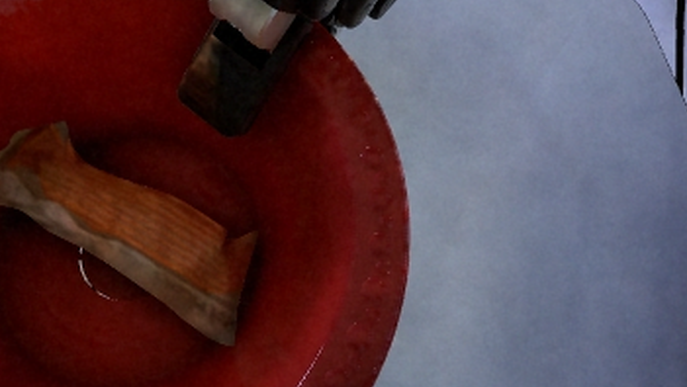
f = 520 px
What's the depth of the surface at (642, 165) in this frame?

Around 31.3 centimeters

Figure out whether the surface at (517, 186) or the surface at (325, 176) is nearer the camera.

The surface at (325, 176)

Which one is closer up, the surface at (261, 192) or the surface at (429, 63)?

The surface at (261, 192)

How far is it from the surface at (517, 186) over to the surface at (472, 354)?

Around 9.6 centimeters

